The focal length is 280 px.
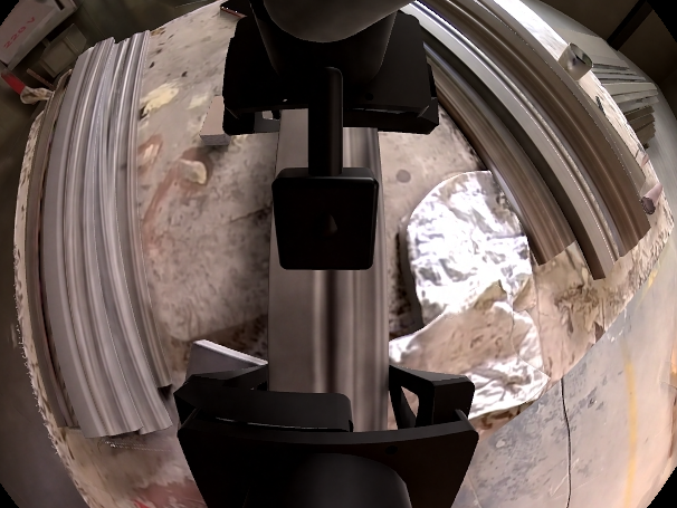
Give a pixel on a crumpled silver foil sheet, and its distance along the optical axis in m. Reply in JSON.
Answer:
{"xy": [457, 287], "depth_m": 0.224}

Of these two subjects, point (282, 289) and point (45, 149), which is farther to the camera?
point (45, 149)

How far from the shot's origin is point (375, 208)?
0.349ft

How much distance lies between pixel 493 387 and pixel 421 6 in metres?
0.51

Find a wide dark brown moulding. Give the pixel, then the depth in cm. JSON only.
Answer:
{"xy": [472, 17], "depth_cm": 26.9}

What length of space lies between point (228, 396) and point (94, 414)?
21.1 centimetres

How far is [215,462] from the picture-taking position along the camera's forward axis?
70 mm

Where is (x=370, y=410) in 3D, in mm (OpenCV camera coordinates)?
(21, 103, 162)

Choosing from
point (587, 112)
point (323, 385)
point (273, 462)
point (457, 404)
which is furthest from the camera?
point (587, 112)

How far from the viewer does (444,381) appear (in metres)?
0.10

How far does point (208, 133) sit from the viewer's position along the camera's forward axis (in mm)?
250

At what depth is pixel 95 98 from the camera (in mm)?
231

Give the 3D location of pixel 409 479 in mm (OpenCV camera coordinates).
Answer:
(25, 78, 72)

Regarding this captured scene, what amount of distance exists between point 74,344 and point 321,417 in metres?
0.26

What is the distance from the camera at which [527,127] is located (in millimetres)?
241

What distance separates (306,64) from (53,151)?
0.38m

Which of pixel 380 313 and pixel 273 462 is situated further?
pixel 380 313

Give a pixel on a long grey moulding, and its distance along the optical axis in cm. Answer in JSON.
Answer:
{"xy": [577, 188], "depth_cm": 22.8}

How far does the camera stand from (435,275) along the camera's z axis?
221mm

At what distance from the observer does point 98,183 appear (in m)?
0.22
